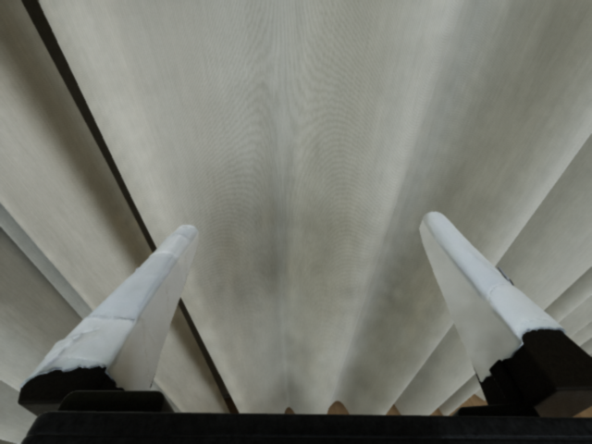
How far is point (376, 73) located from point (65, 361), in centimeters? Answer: They're about 22.6 centimeters apart.
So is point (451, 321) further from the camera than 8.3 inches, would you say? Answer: yes
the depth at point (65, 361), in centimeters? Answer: Its depth is about 6.1 centimeters.
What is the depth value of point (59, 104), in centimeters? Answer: Maybe 22.5 centimeters.
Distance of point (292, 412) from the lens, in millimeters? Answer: Somewhere near 1080 millimeters.
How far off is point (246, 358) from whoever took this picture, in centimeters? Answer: About 51.2 centimeters from the camera.
